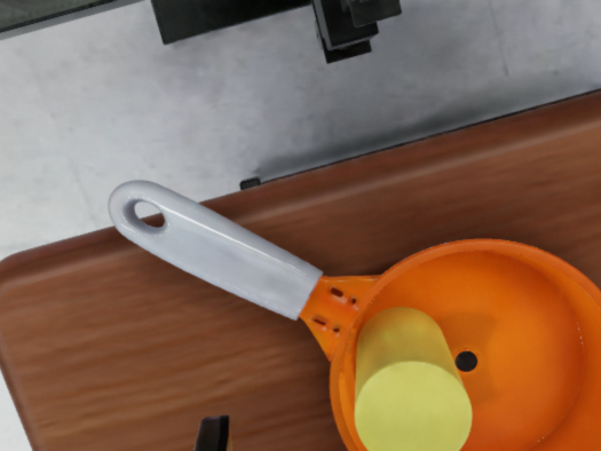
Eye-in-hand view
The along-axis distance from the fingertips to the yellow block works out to 0.6cm.
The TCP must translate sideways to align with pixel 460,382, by 1.3cm to the right.
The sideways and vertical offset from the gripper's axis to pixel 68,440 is 10.7cm to the left and 4.1cm down.
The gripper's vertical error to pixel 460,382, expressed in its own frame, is 0.6cm up.
